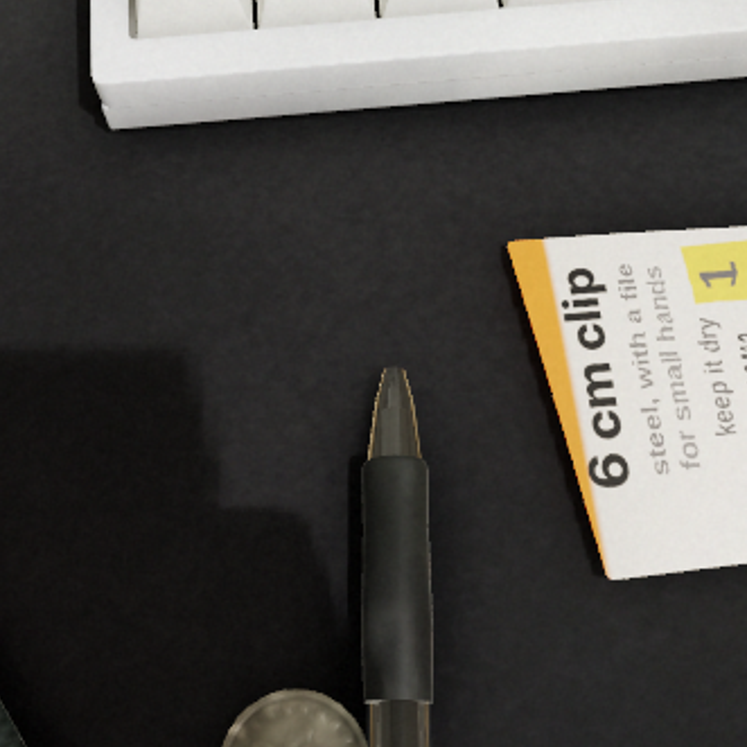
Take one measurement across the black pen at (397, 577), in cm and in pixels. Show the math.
True size: about 1.1 cm
Endpoints: (363, 577), (430, 577)
Size in the image = 430 - 363 = 67 px
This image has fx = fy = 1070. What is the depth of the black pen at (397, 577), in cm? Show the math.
Depth = focal length * true size / size in the image = 1070 * 1.1 / 67 = 17.6 cm
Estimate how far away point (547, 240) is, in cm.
20.1
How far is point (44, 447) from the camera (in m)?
0.192
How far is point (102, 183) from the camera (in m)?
0.215
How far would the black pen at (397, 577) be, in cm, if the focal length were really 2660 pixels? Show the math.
Depth = focal length * true size / size in the image = 2660 * 1.1 / 67 = 43.7 cm
